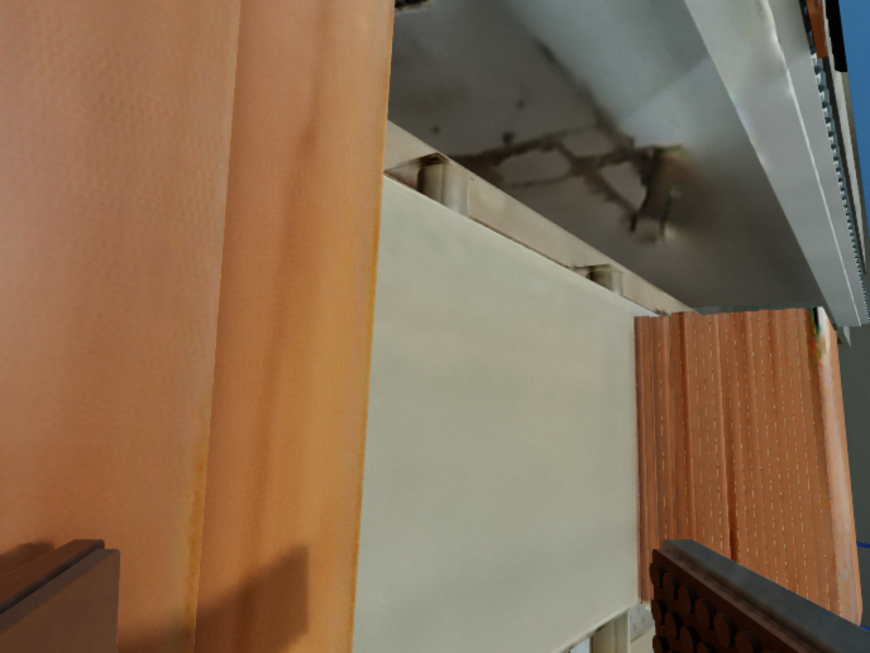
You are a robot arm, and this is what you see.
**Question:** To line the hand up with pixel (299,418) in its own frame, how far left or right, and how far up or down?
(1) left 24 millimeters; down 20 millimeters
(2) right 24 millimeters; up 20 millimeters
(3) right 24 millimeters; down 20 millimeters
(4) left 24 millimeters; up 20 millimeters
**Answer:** 4

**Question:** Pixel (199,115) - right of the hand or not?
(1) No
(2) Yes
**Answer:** 1

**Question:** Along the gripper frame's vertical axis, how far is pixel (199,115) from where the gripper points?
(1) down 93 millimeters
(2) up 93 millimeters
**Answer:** 2

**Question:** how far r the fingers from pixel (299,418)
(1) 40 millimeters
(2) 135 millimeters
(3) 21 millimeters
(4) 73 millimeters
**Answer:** 4

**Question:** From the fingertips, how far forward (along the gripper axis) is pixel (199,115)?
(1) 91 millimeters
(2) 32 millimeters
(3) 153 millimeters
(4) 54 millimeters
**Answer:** 2

